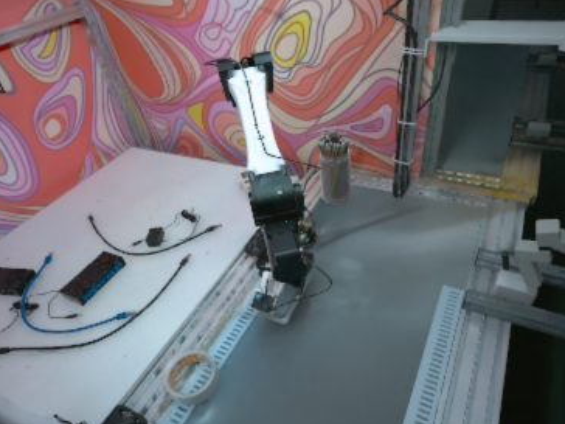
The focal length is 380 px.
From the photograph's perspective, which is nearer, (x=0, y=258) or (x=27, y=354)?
(x=27, y=354)

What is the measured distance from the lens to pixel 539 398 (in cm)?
124.8

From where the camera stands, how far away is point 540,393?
1259mm

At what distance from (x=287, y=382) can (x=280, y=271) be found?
0.221 meters

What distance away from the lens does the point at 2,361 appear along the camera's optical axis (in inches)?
30.40

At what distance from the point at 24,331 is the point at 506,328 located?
99.9 centimetres

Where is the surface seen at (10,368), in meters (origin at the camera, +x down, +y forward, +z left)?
(0.318, 0.754, 0.548)

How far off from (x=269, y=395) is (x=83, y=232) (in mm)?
743

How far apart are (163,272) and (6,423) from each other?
1.782ft

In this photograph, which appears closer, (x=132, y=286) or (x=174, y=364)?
(x=174, y=364)

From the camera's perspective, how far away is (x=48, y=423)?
45.6 centimetres

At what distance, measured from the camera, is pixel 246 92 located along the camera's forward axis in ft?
2.072

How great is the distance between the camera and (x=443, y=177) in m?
1.076

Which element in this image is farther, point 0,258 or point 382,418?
point 0,258

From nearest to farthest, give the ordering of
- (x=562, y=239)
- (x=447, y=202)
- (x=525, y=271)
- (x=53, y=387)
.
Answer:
(x=562, y=239), (x=525, y=271), (x=53, y=387), (x=447, y=202)

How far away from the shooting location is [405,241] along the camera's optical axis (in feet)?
2.925

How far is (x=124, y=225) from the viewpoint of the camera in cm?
107.9

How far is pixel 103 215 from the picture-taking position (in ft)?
3.724

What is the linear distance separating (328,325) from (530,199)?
652 millimetres

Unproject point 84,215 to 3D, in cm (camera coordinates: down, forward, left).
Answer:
(1.4, 114.8, 58.6)

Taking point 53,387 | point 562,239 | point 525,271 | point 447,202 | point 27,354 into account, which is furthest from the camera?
point 447,202

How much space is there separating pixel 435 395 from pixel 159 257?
69.8 cm

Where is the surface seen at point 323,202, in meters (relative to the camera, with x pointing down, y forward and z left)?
(-0.022, 1.051, -0.116)
